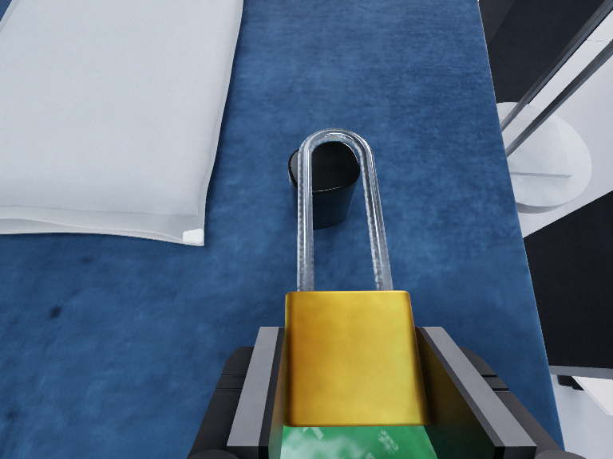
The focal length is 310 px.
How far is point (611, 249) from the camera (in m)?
0.25
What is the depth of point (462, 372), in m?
0.06
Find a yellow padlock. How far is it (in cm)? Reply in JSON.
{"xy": [370, 385], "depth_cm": 7.4}
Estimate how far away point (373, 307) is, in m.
0.08
